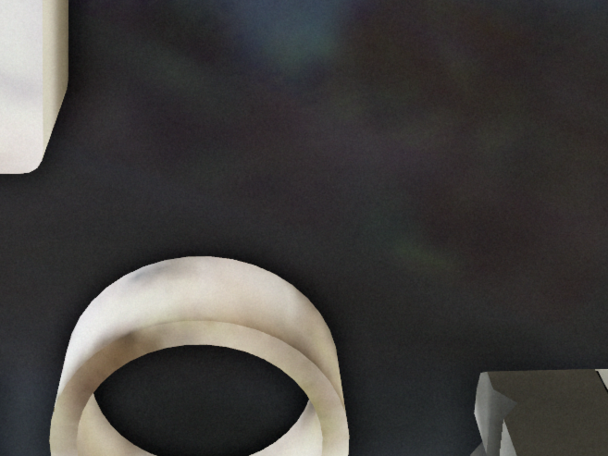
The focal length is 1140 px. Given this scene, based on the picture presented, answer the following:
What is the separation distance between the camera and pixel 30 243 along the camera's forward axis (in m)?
0.112

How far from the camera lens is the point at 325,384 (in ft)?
0.348

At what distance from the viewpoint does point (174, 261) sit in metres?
0.112

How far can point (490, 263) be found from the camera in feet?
0.380

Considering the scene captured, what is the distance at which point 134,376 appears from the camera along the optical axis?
0.120 m

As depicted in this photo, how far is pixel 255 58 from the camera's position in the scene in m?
0.104

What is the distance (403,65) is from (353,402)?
0.125 ft

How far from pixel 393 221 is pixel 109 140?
29mm

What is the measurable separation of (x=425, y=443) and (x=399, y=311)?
0.018m

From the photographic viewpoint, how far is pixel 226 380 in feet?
0.395

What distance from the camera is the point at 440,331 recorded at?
119 mm

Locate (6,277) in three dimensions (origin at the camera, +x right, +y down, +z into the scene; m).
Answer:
(-0.030, 0.005, 0.113)

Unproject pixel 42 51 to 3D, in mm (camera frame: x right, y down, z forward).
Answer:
(-20, -13, 86)
